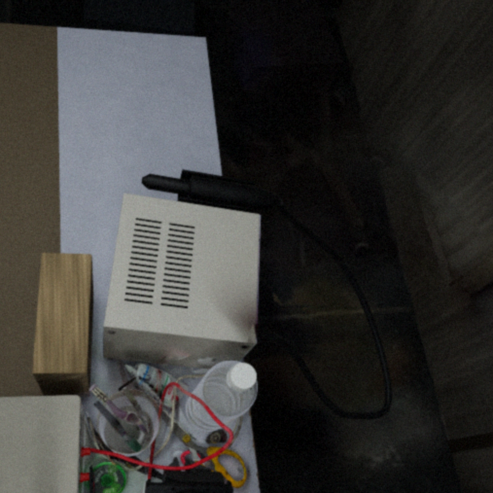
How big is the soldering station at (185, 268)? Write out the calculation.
Actual span ≈ 23.4 cm
Edge pixels: (177, 365), (192, 198)
Apparent span = √((192 - 177)² + (365 - 198)²) = 168 px
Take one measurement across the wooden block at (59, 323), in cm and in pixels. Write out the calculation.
Actual span ≈ 6.9 cm
Edge pixels: (36, 323), (92, 325)
Apparent span = √((92 - 36)² + (325 - 323)²) = 56 px
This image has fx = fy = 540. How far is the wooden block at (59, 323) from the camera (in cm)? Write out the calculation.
Depth = focal length · actual span / apparent span = 540 · 6.9 / 56 = 66.5 cm
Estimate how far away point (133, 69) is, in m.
0.980
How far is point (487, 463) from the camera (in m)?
1.457
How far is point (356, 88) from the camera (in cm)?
208.6
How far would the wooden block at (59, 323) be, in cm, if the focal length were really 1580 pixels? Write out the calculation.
Depth = focal length · actual span / apparent span = 1580 · 6.9 / 56 = 194.7 cm
